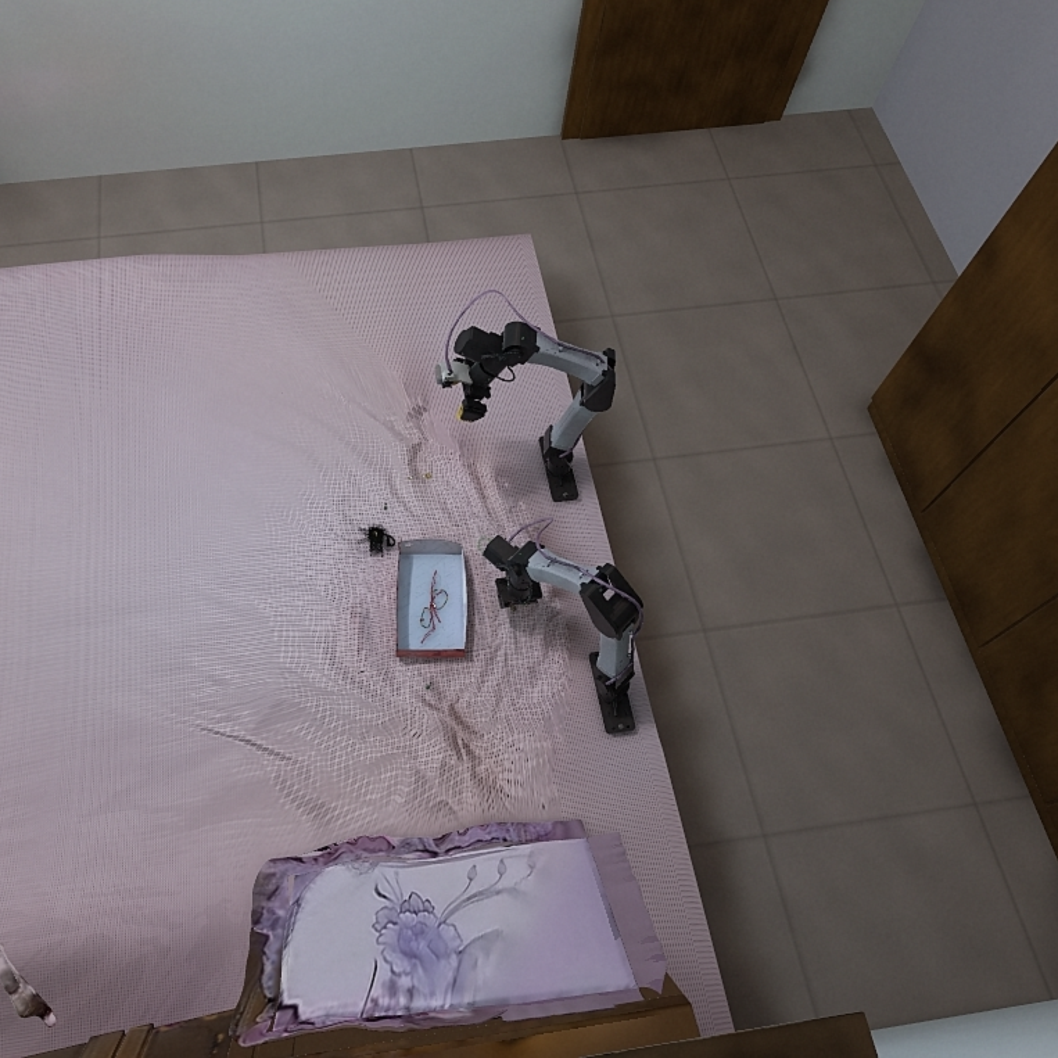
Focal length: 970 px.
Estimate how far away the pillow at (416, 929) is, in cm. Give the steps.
Real span ≈ 79.0 cm
Edge pixels: (249, 946), (646, 907)
Apparent span = √((646 - 249)² + (946 - 907)²) = 399 px
Depth = focal length × real span / apparent span = 970 × 79.0 / 399 = 192.1 cm
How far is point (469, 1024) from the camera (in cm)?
168.1
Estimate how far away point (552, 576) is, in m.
2.05
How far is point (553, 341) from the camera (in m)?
2.12
